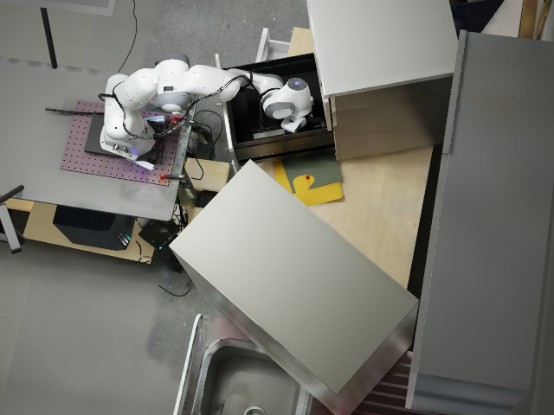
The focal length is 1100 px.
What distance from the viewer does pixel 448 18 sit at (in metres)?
3.695

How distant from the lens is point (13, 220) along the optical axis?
17.339 ft

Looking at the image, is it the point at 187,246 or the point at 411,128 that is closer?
the point at 187,246

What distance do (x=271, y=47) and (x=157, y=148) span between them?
64.1cm

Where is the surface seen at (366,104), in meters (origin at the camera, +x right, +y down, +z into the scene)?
(0.308, -0.355, 3.782)

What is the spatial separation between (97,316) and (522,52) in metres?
2.711

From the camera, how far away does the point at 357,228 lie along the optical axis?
13.815 ft

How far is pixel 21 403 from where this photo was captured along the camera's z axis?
5.018m

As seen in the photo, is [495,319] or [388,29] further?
[388,29]

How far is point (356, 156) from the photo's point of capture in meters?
4.265

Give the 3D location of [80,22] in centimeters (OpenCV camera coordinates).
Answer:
(-99.2, -93.5, 557.1)

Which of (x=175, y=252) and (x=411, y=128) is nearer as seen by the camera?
(x=175, y=252)

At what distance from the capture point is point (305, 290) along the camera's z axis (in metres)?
3.368

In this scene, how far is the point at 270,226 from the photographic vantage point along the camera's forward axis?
3.437 metres

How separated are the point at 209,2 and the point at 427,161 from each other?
179.1cm

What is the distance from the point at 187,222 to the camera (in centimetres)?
508.8

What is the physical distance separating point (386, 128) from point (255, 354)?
992mm

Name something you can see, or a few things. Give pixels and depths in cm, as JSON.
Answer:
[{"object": "beige file cabinet", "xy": [352, 339], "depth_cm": 331.1}]
